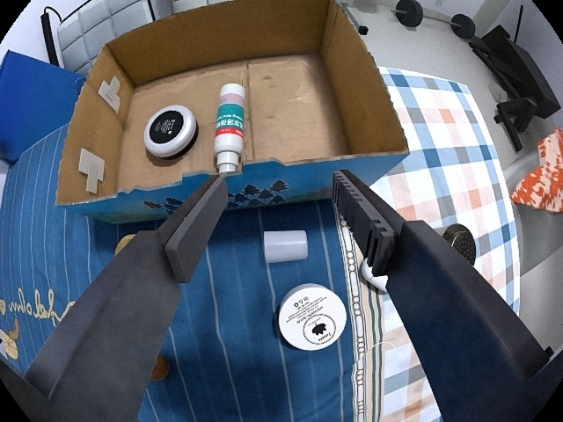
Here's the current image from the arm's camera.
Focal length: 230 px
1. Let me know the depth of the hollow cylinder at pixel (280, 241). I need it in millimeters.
approximately 226 mm
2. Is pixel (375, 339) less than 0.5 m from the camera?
yes
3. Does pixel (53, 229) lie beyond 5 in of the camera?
yes
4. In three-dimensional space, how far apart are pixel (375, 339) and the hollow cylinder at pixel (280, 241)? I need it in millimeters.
approximately 175 mm
